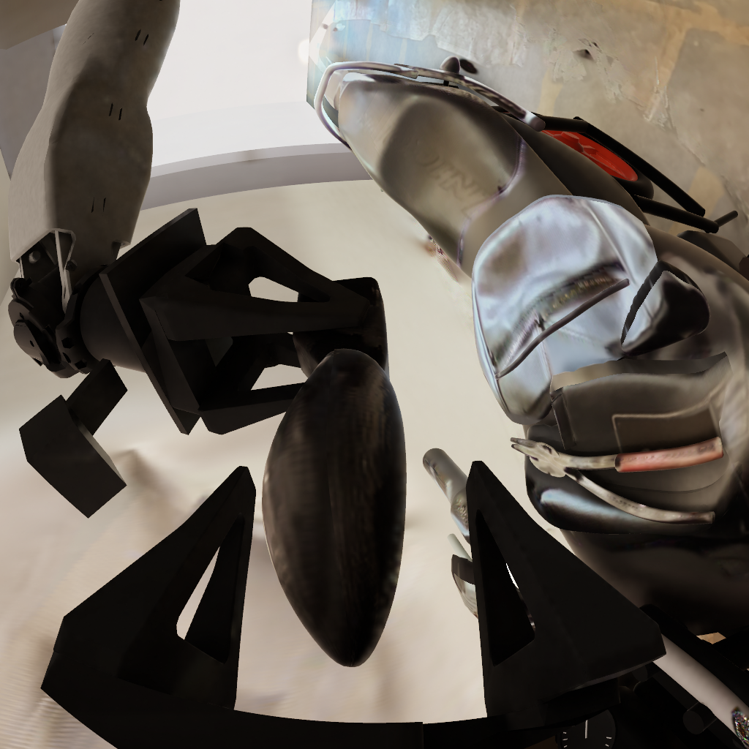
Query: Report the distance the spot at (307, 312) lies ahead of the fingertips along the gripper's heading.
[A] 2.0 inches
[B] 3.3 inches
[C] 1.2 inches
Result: [A]
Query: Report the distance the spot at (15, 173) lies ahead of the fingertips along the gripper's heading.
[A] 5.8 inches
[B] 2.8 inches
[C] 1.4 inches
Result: [A]
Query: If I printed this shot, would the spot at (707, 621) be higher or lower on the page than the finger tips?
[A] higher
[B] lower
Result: [B]
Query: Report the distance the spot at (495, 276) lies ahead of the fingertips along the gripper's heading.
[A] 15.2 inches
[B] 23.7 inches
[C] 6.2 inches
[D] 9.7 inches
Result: [A]
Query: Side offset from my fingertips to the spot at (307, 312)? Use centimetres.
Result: left 2.0 centimetres
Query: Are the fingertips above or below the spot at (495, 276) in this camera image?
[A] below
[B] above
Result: [A]
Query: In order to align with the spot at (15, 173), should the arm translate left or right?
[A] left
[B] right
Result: [A]
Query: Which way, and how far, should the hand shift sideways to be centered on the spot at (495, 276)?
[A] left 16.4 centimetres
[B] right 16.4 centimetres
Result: [B]
